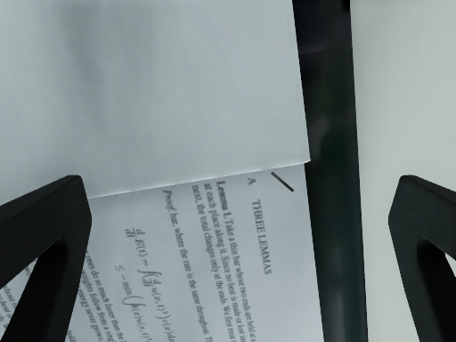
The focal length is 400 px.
Point (x=346, y=170) lies roughly 5.9 cm from the fingertips.
Measured sideways from the fingers, the position of point (x=67, y=164) is 4.7 cm to the left.
Centering the tool tip on point (x=152, y=251) calls for a sideways translation of 3.0 cm to the left.
The remaining forward travel before the fingers are even with point (x=67, y=164) is 1.9 cm.
The depth of point (x=152, y=251) is 14.4 cm.
